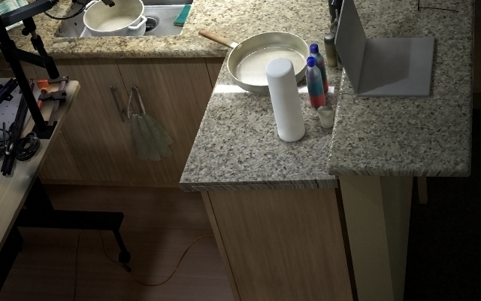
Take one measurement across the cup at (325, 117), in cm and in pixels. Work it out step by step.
Real size ≈ 7.4 cm
Opposite edges: (325, 104), (325, 127)
Apparent size = 127 − 104 = 23 px
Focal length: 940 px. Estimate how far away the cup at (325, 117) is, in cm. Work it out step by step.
Depth = focal length × real size / apparent size = 940 × 7.4 / 23 = 302.4 cm
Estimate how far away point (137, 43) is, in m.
3.512
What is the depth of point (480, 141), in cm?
402.8
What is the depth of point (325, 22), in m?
3.391
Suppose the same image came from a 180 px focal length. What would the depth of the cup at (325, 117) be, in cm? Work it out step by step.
Depth = focal length × real size / apparent size = 180 × 7.4 / 23 = 57.9 cm
